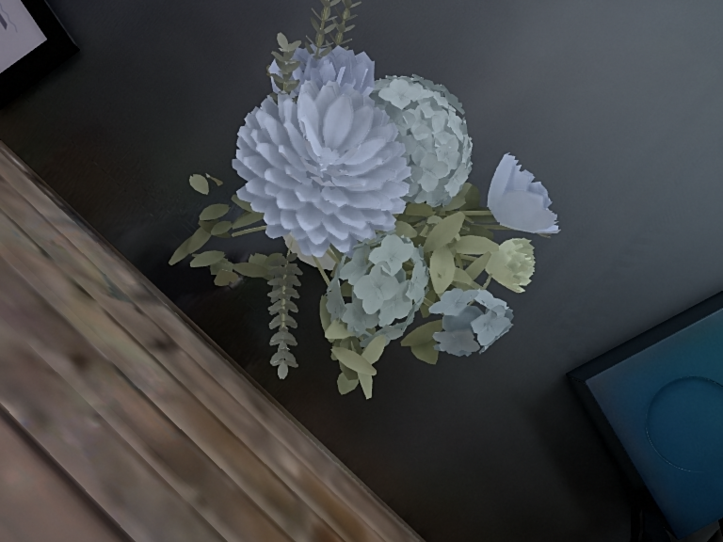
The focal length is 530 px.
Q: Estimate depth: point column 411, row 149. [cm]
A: 29.4
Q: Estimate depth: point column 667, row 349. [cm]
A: 46.4
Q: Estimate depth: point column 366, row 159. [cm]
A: 25.9
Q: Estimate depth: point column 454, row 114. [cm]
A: 31.7
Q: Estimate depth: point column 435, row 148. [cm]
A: 30.3
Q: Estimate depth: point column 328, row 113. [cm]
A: 26.2
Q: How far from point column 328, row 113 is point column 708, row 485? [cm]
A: 44.8
